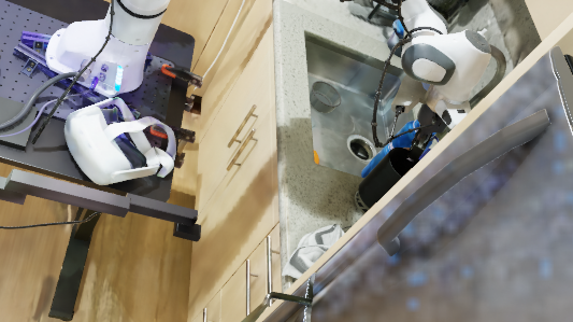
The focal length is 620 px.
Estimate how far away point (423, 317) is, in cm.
67.3
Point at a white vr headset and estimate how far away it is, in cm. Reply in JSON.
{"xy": [104, 140], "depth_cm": 131.5}
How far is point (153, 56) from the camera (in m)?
1.643
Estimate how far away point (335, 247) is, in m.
1.030
